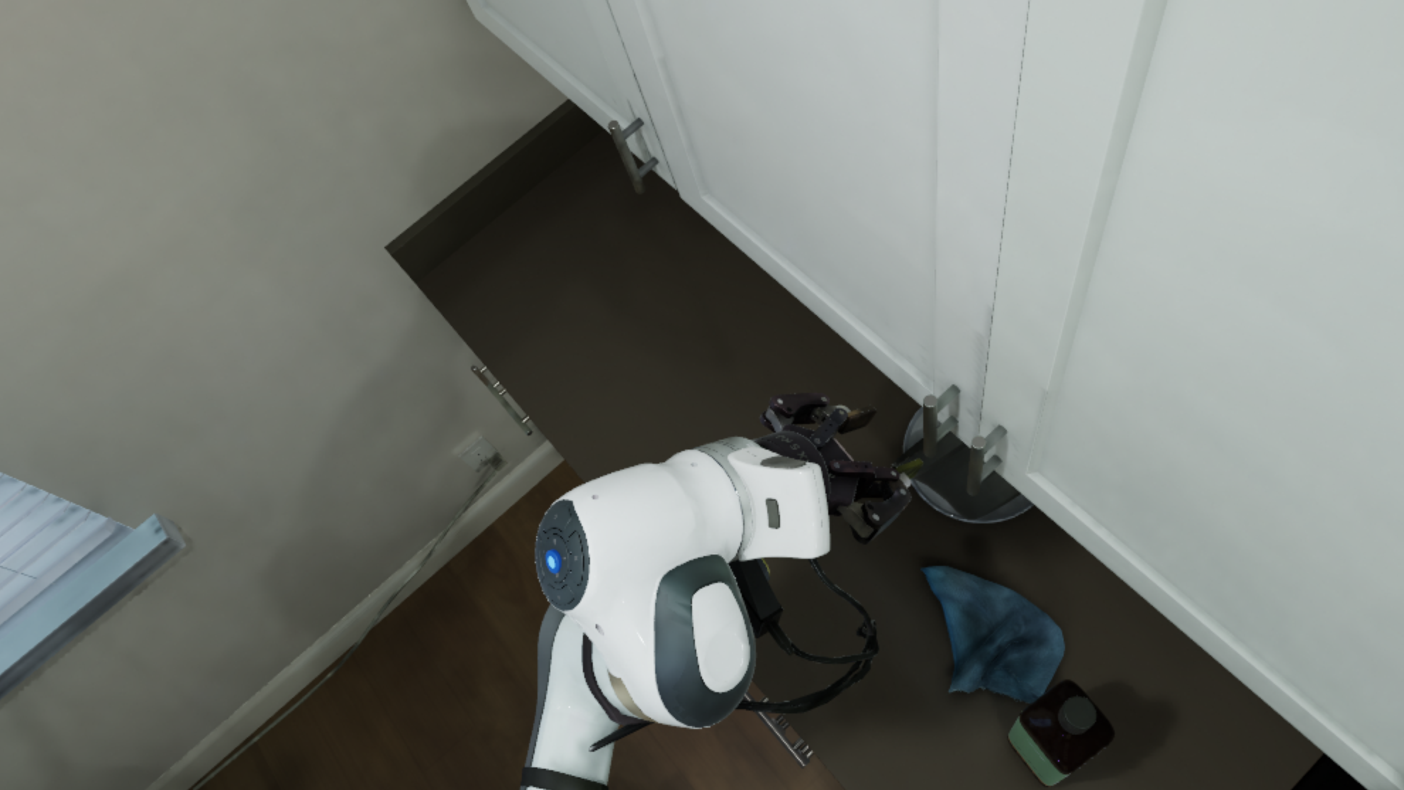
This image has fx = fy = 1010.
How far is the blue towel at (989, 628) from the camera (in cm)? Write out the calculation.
Physical size ≈ 13.4 cm
Endpoints: (981, 687), (996, 583)
Size in pixels = √((996 - 981)² + (687 - 583)²) = 105 px
Distance = focal length · physical size / size in pixels = 1010 · 13.4 / 105 = 128.9 cm
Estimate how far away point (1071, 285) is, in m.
0.62
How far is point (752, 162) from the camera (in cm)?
95.3
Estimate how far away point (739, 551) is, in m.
0.72
